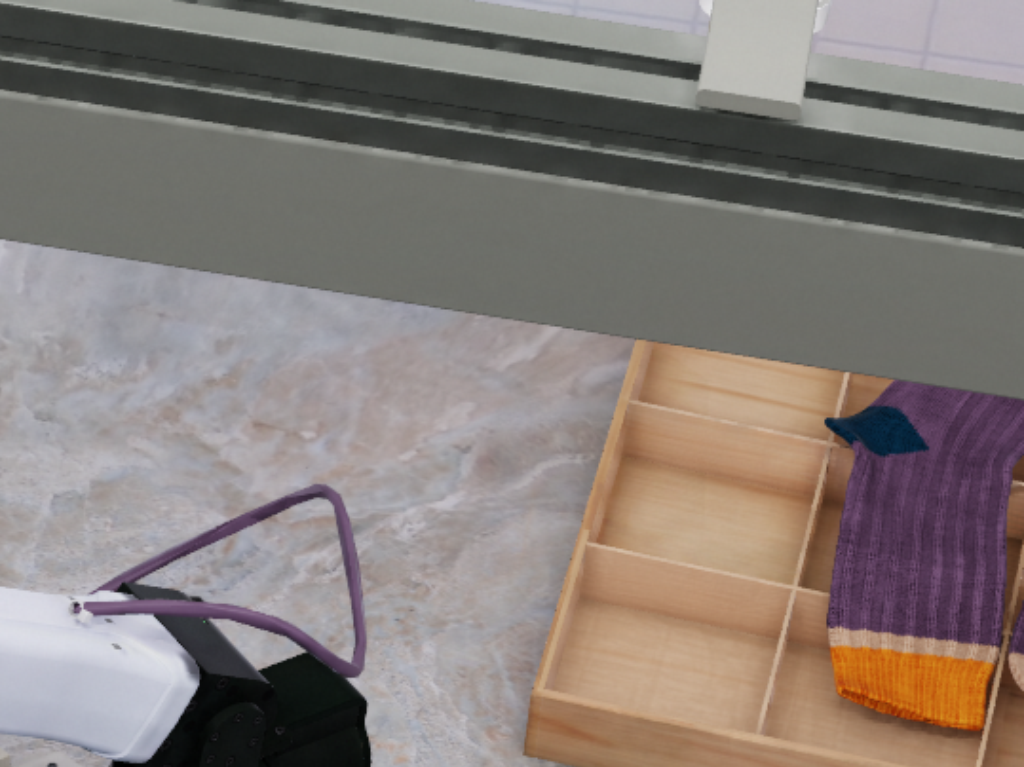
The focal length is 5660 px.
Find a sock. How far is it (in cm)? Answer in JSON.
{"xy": [931, 665], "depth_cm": 284.6}
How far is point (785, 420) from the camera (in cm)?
301.7
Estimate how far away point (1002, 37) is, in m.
3.059
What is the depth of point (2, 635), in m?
2.355
